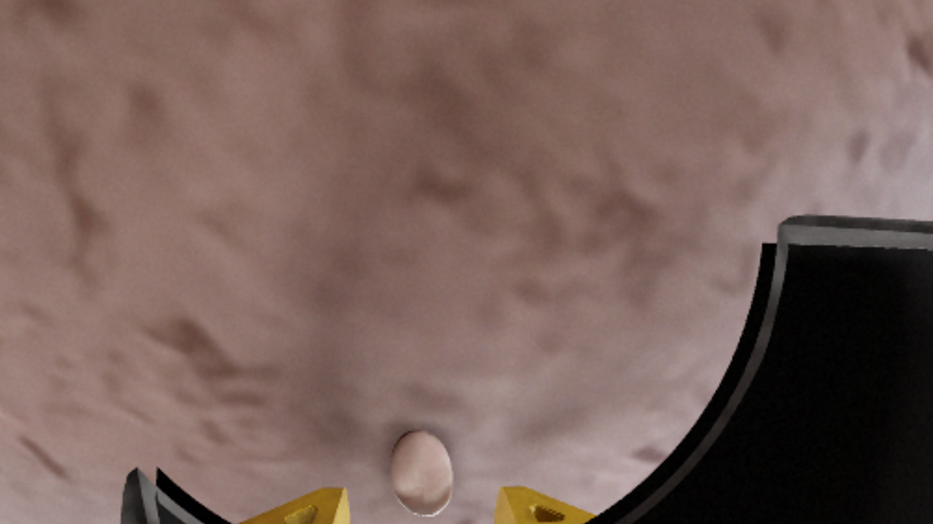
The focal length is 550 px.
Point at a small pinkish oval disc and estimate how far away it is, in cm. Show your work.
Location: (432, 480)
Edges: (390, 472), (451, 472)
Span in pixels = 451 - 390 = 61 px
True span: about 1.3 cm
Depth = focal length * true span / span in pixels = 550 * 1.3 / 61 = 11.7 cm
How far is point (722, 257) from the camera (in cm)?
9.1
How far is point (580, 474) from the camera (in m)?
0.118
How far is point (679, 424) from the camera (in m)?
0.111
